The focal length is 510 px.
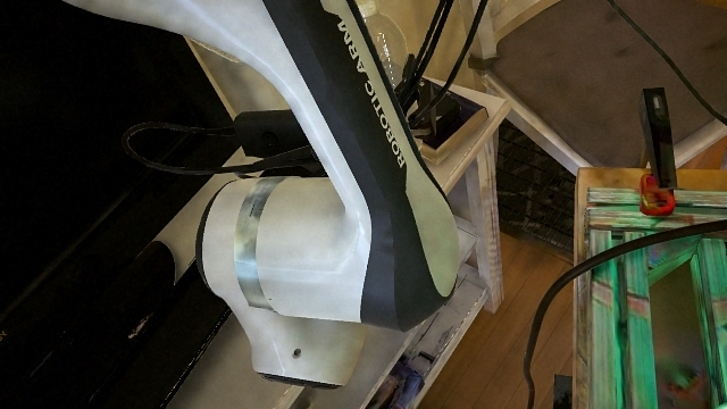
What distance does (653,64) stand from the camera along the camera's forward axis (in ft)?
2.941

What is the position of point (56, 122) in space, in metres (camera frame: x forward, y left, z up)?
(0.531, 0.322, 0.086)

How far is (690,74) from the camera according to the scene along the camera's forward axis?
862mm

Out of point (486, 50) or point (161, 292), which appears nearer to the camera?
point (161, 292)

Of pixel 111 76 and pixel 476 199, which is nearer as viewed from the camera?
pixel 111 76

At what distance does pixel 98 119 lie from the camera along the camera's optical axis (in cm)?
56.7

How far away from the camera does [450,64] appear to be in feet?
4.323

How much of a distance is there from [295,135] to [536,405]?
0.906m

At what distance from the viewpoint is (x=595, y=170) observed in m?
0.473

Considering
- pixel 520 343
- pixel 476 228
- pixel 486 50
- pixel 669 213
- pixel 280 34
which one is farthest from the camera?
pixel 520 343

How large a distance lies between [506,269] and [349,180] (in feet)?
3.554

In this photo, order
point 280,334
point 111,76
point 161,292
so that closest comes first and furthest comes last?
point 280,334 < point 111,76 < point 161,292

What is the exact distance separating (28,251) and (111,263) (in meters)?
0.099

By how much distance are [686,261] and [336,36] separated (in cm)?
34.0

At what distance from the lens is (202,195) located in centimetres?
77.0

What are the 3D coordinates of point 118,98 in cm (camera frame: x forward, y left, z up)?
(57.8, 28.0, 12.1)

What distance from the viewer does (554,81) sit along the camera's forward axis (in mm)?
934

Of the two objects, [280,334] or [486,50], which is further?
[486,50]

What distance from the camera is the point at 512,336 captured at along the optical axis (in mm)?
1160

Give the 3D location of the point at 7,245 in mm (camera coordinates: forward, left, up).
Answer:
(535, 376, -44)

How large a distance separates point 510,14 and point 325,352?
862 millimetres

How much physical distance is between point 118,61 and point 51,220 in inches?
7.57

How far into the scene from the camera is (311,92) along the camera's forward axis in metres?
0.230
